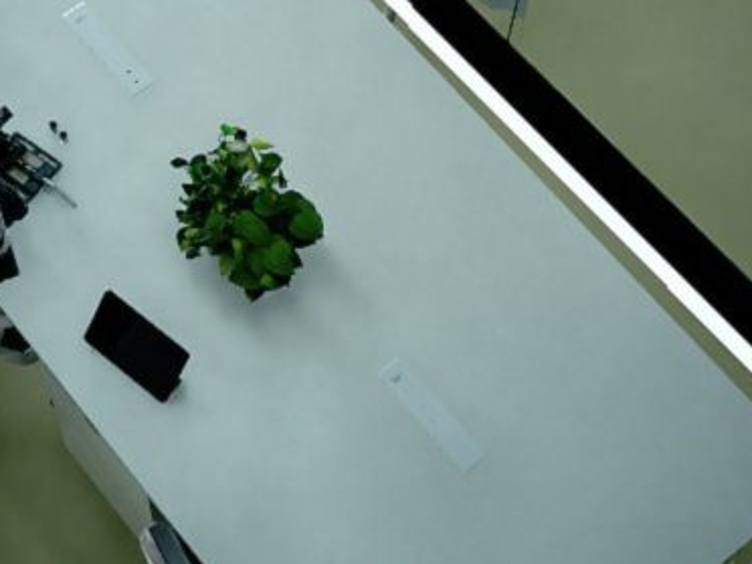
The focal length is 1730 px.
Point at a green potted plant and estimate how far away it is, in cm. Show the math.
Position in the image: (267, 219)
Opposite edges: (198, 156), (285, 284)
Span in the image = √((285 - 198)² + (284 - 156)²) = 155 px
Real span ≈ 36.3 cm
Depth = focal length · real span / span in the image = 1730 · 36.3 / 155 = 405.2 cm
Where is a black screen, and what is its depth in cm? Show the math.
Position in the image: (158, 350)
Opposite edges: (95, 314), (180, 381)
Span in the image = √((180 - 95)² + (381 - 314)²) = 108 px
Real span ≈ 25.1 cm
Depth = focal length · real span / span in the image = 1730 · 25.1 / 108 = 402.1 cm
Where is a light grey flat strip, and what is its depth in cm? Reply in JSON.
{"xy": [94, 29], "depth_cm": 429.5}
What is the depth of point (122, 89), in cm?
421.8
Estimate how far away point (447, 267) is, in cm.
401.6
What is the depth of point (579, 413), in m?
3.86
